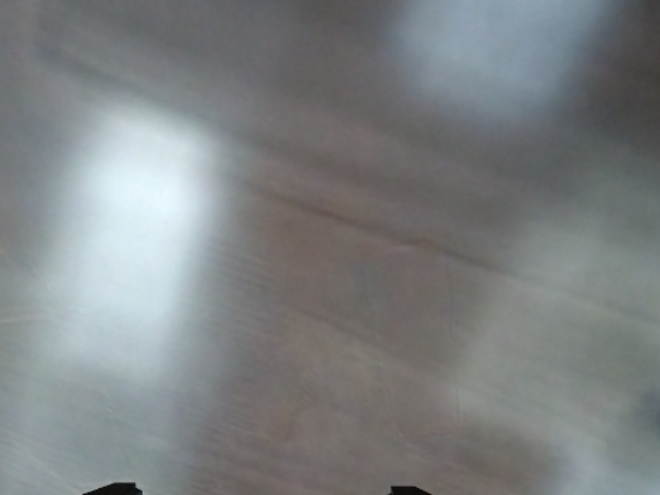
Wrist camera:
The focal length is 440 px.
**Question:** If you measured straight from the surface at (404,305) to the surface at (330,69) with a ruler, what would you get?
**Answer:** 11.3 cm

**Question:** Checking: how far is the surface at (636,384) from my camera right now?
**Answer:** 22.6 cm

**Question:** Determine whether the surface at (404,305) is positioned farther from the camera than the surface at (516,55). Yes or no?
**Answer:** Yes

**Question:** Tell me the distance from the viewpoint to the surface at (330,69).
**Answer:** 18.4 cm

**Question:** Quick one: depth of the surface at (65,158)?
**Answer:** 19.5 cm

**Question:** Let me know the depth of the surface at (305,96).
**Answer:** 18.7 cm

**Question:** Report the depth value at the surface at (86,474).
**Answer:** 24.2 cm

